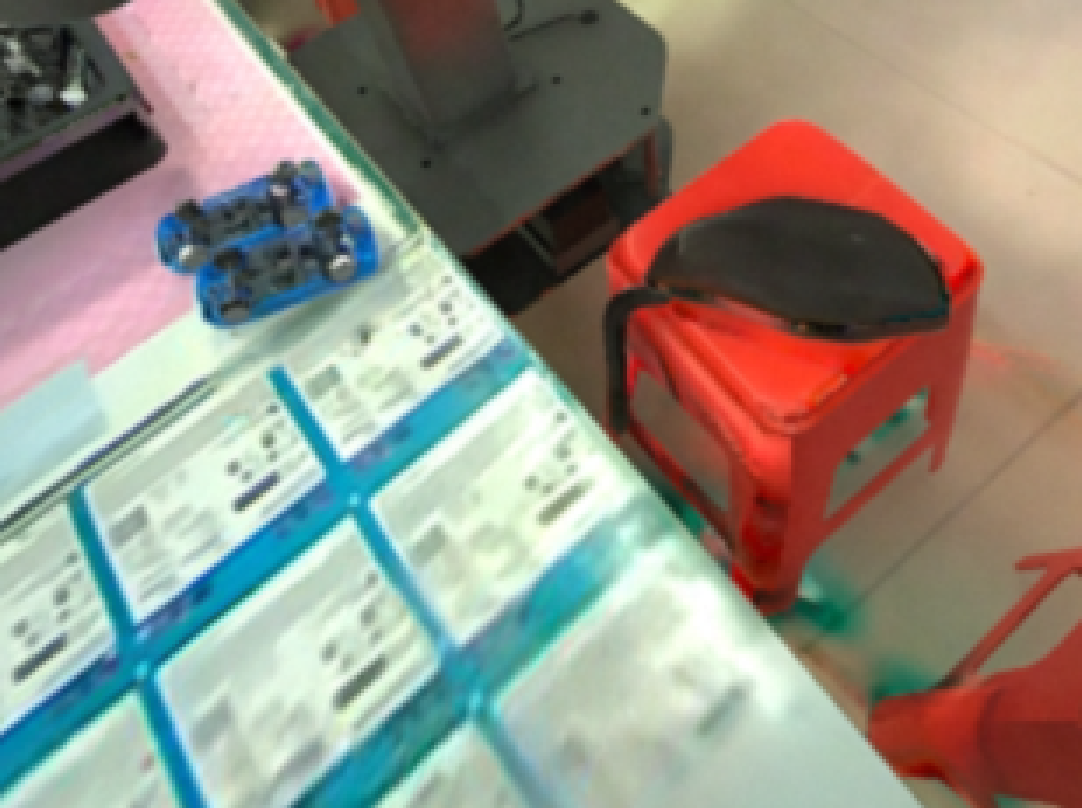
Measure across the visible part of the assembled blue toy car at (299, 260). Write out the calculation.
Real span ~ 13.6 cm
Endpoints: (193, 300), (374, 233)
Apparent span = sqrt((374 - 193)**2 + (300 - 233)**2) = 193 px
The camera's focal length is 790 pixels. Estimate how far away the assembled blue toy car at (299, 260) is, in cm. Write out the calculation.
Distance = focal length * real span / apparent span = 790 * 13.6 / 193 = 55.7 cm
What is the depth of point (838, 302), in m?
0.713
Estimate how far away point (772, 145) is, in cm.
88.0
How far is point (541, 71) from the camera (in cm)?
112.5
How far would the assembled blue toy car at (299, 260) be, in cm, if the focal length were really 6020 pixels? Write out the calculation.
Distance = focal length * real span / apparent span = 6020 * 13.6 / 193 = 424.2 cm
